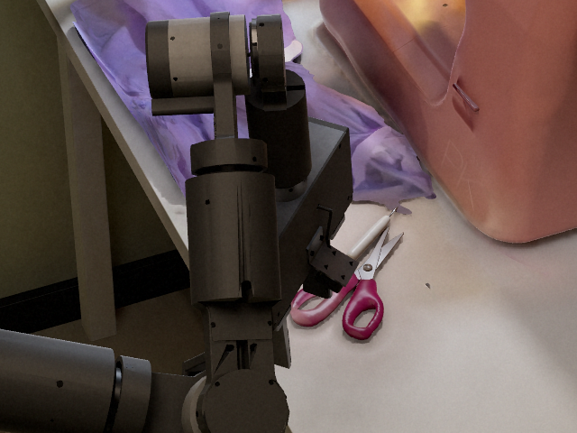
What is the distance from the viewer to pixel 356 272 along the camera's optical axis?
2145 millimetres

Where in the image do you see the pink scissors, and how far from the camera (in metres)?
(369,298), 2.113 metres

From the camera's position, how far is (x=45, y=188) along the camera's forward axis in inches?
124.53

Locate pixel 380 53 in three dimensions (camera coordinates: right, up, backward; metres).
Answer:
(0.091, 0.159, -2.303)

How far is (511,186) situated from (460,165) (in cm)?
7.5

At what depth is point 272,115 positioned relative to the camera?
1761 millimetres

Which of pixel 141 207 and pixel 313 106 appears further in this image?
pixel 141 207

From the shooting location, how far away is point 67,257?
10.679 ft

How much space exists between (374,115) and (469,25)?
219 millimetres

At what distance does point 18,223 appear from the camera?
318.2 cm

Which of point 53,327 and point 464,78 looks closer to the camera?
point 464,78

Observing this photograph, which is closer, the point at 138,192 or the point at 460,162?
the point at 460,162

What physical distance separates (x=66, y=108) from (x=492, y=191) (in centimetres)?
101.2

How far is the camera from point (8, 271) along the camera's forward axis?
127.10 inches

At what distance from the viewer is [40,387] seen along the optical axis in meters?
1.692

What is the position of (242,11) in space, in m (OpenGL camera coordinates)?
(-0.047, 0.213, -2.436)

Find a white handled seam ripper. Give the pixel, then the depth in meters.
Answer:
[352,253], 2.156 meters

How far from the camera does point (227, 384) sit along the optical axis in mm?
1698

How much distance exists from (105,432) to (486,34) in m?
0.571
